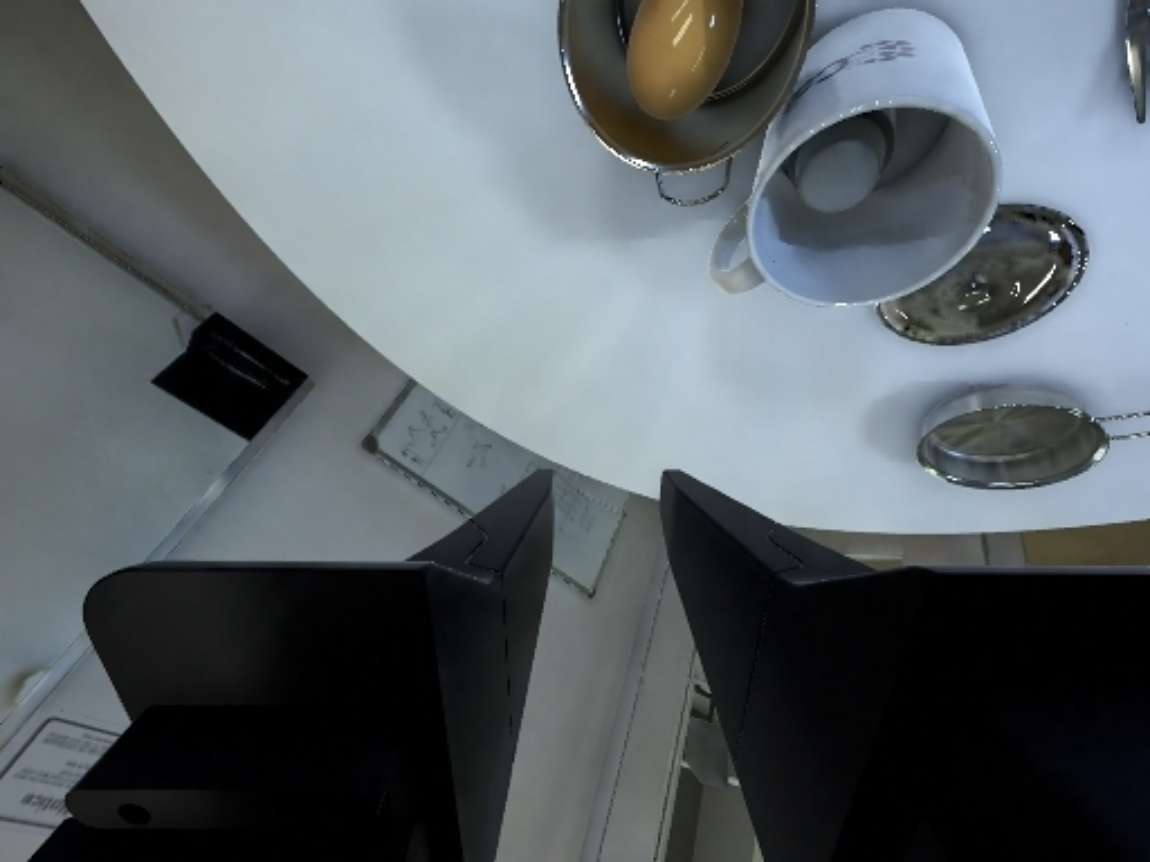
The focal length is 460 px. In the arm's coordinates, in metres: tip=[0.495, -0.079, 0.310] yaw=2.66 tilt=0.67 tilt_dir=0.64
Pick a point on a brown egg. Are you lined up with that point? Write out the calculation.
Brown egg: pixel (665, 43)
Spot straight below the gripper: (740, 101)
Error right in the picture ≈ -0.035 m
Error up in the picture ≈ 0.034 m
Picture right, in the arm's axes = (cos(yaw), sin(yaw)) = (cos(2.66), sin(2.66)) = (-0.886, 0.463)
Picture up, in the arm's axes = (-sin(yaw), cos(yaw)) = (-0.463, -0.886)
Move = error right × picture right + error up × picture up = -0.035 × (-0.886, 0.463) + 0.034 × (-0.463, -0.886) = (0.015, -0.046) m
Target = tip + move = (0.495, -0.079) + (0.015, -0.046) = (0.510, -0.125) m
Distance to move = √(0.015² + (-0.046)²) = 0.048 m
Lined up (within 0.02 m)? 0.048 ≥ 0.02, so no
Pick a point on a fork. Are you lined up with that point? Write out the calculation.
Fork: pixel (1137, 48)
Spot straight below the gripper: (740, 101)
Error right in the picture ≈ 0.142 m
Error up in the picture ≈ 0.038 m
Picture right, in the arm's axes = (cos(yaw), sin(yaw)) = (cos(2.66), sin(2.66)) = (-0.886, 0.463)
Picture up, in the arm's axes = (-sin(yaw), cos(yaw)) = (-0.463, -0.886)
Move = error right × picture right + error up × picture up = 0.142 × (-0.886, 0.463) + 0.038 × (-0.463, -0.886) = (-0.143, 0.032) m
Target = tip + move = (0.495, -0.079) + (-0.143, 0.032) = (0.352, -0.047) m
Distance to move = √((-0.143)² + 0.032²) = 0.147 m
Lined up (within 0.02 m)? 0.147 ≥ 0.02, so no
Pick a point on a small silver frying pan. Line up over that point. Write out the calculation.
Small silver frying pan: pixel (1052, 429)
Spot straight below the gripper: (740, 101)
Error right in the picture ≈ 0.270 m
Error up in the picture ≈ -0.169 m
Picture right, in the arm's axes = (cos(yaw), sin(yaw)) = (cos(2.66), sin(2.66)) = (-0.886, 0.463)
Picture up, in the arm's axes = (-sin(yaw), cos(yaw)) = (-0.463, -0.886)
Move = error right × picture right + error up × picture up = 0.270 × (-0.886, 0.463) + (-0.169) × (-0.463, -0.886) = (-0.161, 0.275) m
Target = tip + move = (0.495, -0.079) + (-0.161, 0.275) = (0.334, 0.196) m
Distance to move = √((-0.161)² + 0.275²) = 0.319 m
Lined up to begin with (within 0.02 m)? 0.319 ≥ 0.02, so no
